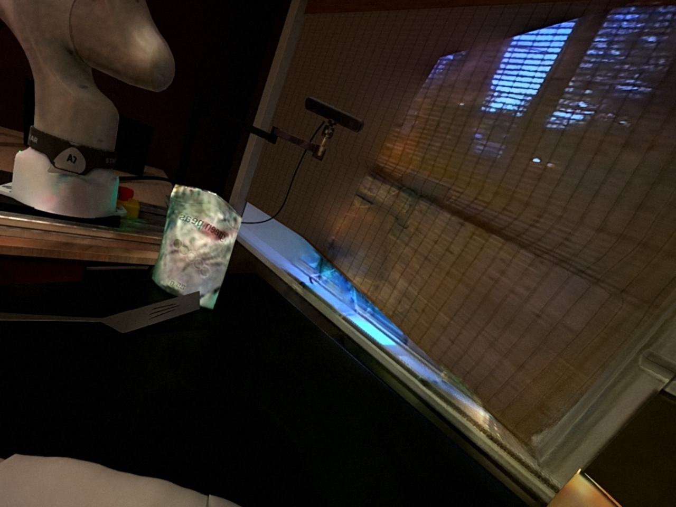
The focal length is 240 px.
The distance separating the spot at pixel (205, 0) and the silver spatula at (127, 318) is roughly 167 cm.
The distance separating the spot at pixel (98, 309) and the spot at pixel (21, 162) is roughly 34 cm.
The distance separating the spot at pixel (194, 254) and the spot at pixel (374, 419) is roughly 42 cm.
The distance separating the spot at pixel (218, 78) and the spot at pixel (214, 447) is roughly 179 cm.
The spot at pixel (194, 254) has a depth from the camera of 45 cm.
Comparing how far the silver spatula at (127, 318) and the spot at pixel (218, 78) are from the camera, the farther is the spot at pixel (218, 78).
